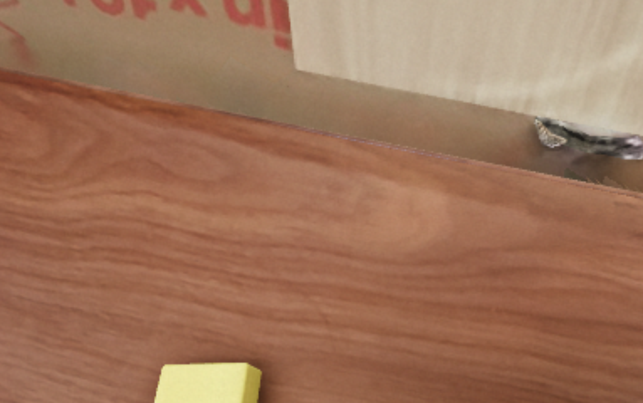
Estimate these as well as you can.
Work out how far point column 276, row 187 is from the camera's viewpoint. [meters] Answer in a sentence.
From the viewpoint of this photo, point column 276, row 187 is 0.229 metres away.
Who's closer to the camera, point column 603, row 193 or point column 83, row 5? Answer in a sentence.
In this photo, of point column 603, row 193 and point column 83, row 5, the one closer to the camera is point column 603, row 193.
From the camera, how far is point column 497, row 84? [meters] Answer in a sentence.
The depth of point column 497, row 84 is 0.229 metres.
Tell me which of point column 329, row 227 and point column 350, row 26 is more distant from the lens. Answer in a sentence.
As for point column 329, row 227 and point column 350, row 26, the farther away is point column 350, row 26.
What depth would a depth sensor at the camera report for point column 501, row 366? [meters] Answer in a sentence.
The distance from the camera to point column 501, row 366 comes out to 0.168 metres.
